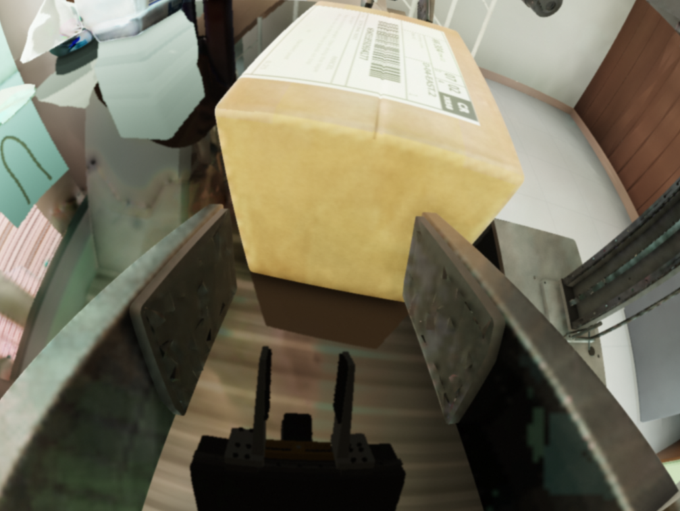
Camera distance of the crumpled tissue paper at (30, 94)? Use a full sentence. From the lens, the crumpled tissue paper at (30, 94) is about 8.6 in away.
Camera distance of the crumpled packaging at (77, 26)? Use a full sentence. From the lens, the crumpled packaging at (77, 26) is about 9.7 in away.
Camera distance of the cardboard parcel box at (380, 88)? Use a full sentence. From the lens, the cardboard parcel box at (380, 88) is about 3.2 in away.
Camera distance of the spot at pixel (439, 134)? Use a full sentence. From the lens, the spot at pixel (439, 134) is about 2.9 in away.
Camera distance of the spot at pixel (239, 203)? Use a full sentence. From the lens, the spot at pixel (239, 203) is about 4.0 in away.
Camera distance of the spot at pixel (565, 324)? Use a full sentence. From the lens, the spot at pixel (565, 324) is about 25.0 in away.
